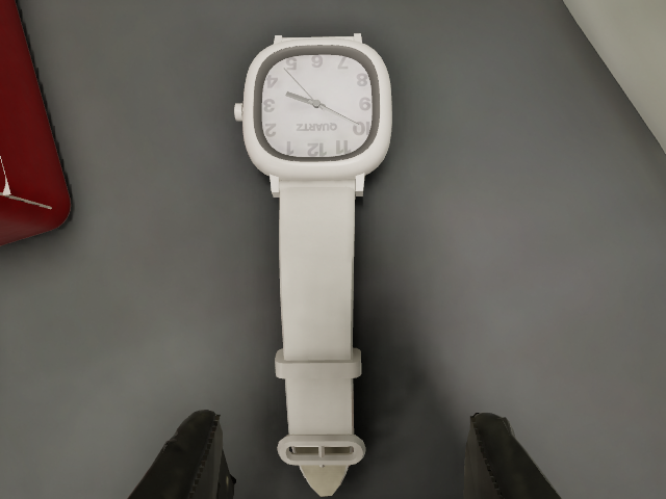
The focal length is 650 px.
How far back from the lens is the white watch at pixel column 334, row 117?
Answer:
about 145 mm
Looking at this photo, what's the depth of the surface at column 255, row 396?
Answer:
about 159 mm
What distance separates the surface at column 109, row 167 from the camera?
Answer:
about 163 mm
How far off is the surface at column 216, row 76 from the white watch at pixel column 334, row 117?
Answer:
about 38 mm
